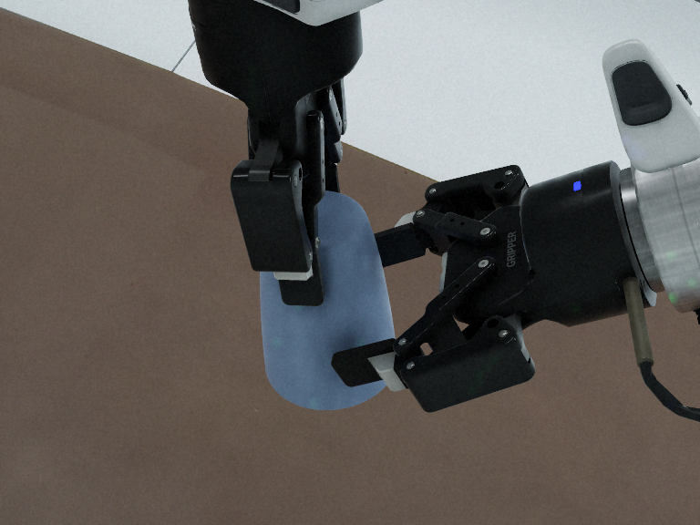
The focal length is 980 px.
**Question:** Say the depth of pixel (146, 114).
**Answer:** I'd say 42.2 inches.

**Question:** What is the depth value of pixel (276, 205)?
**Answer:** That's 16.7 inches.

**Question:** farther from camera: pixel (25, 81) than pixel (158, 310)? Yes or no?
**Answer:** yes

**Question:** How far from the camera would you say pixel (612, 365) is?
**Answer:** Around 39.6 inches.

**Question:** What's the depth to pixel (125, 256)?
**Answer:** That's 36.5 inches.

